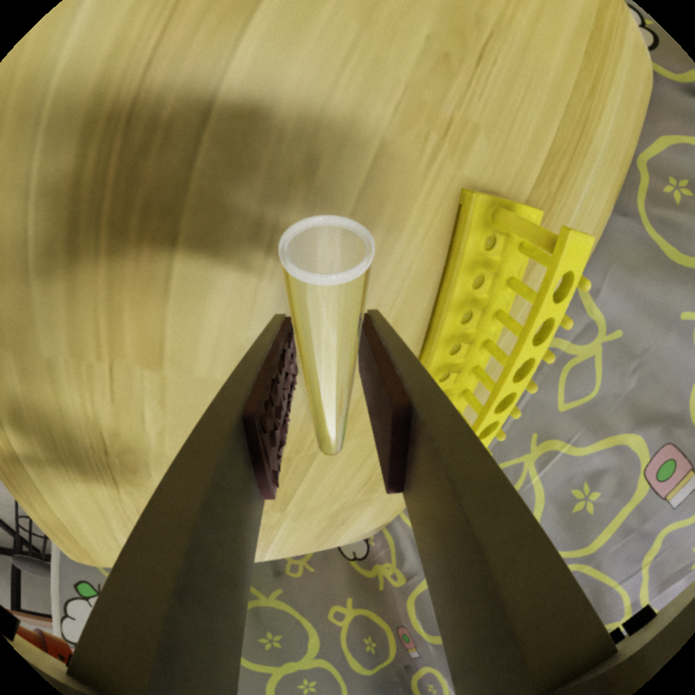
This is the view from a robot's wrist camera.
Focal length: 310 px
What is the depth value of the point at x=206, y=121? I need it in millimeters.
103 mm

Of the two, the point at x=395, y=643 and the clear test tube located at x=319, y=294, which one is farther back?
the point at x=395, y=643

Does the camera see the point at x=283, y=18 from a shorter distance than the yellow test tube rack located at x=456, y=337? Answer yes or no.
yes

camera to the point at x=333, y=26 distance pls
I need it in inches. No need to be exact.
4 in

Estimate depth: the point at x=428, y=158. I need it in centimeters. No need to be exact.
15 cm

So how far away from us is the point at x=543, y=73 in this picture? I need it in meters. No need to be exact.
0.13 m

